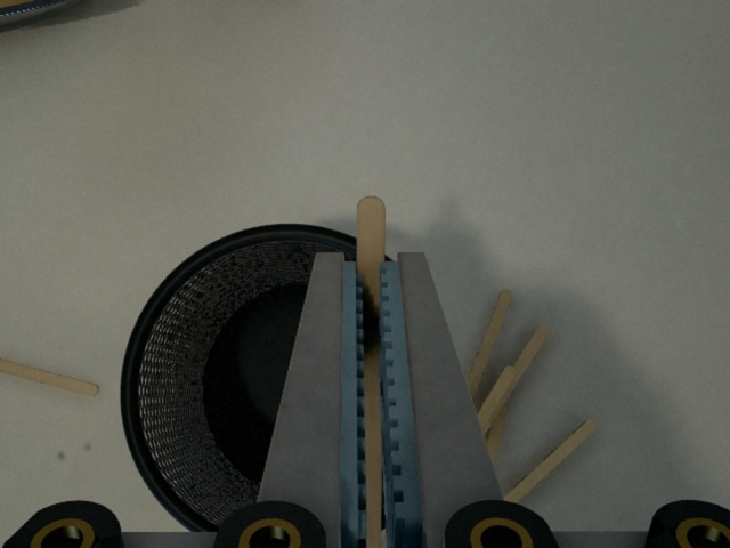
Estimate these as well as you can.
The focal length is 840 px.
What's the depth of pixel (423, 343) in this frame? Its depth is about 0.121 metres.
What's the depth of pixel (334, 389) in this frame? Its depth is about 0.111 metres.
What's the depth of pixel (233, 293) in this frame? Its depth is about 0.292 metres.
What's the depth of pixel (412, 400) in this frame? Its depth is about 0.110 metres.
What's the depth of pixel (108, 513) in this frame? Its depth is about 0.085 metres.
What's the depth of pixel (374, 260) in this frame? Its depth is about 0.144 metres.
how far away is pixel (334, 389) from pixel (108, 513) Around 0.035 metres.
